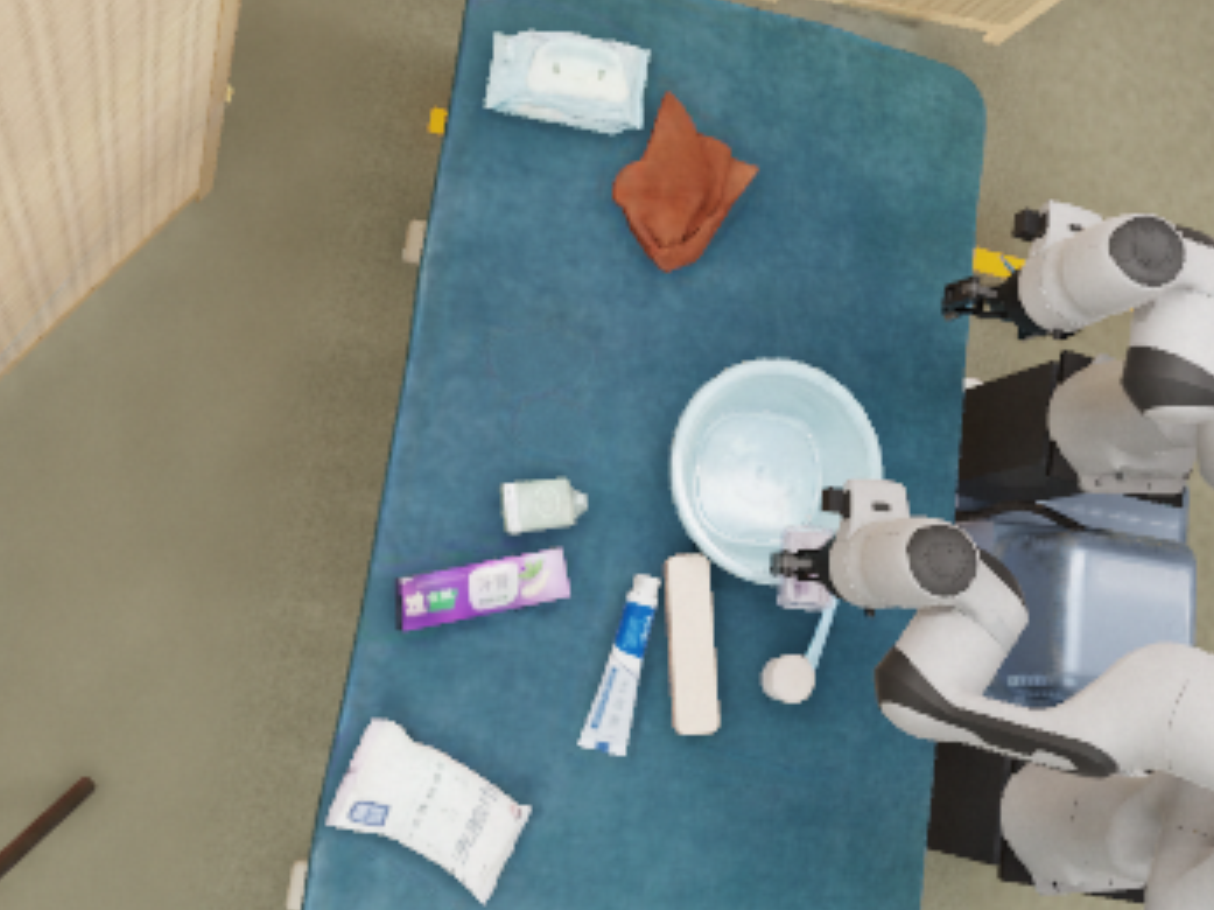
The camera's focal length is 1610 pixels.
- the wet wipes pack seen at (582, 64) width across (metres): 0.11
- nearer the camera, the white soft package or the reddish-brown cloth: white soft package
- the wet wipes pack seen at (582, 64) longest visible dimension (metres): 0.19
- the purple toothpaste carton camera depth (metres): 1.77
